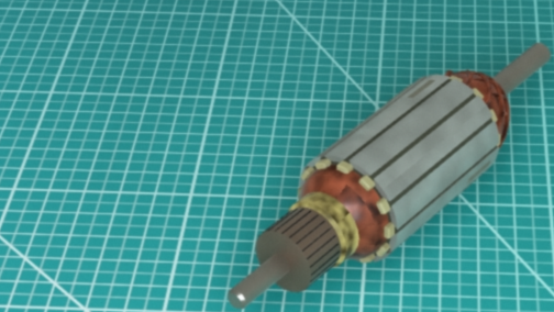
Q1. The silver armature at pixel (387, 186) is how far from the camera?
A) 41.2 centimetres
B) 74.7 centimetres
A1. A

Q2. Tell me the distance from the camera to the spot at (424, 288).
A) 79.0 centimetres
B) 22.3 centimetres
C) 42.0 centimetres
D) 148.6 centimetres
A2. C

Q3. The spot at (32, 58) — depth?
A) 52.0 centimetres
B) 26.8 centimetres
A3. A

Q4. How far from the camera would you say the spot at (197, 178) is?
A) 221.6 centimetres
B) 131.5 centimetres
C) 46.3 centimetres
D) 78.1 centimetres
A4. C

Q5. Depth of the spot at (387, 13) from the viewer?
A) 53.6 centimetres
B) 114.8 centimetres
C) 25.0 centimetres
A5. A

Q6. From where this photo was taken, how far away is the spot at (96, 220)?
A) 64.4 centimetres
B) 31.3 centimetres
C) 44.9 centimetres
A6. C

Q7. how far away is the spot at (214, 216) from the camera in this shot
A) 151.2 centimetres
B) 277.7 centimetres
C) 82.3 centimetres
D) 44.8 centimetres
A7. D

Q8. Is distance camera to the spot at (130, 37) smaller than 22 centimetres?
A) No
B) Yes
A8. A

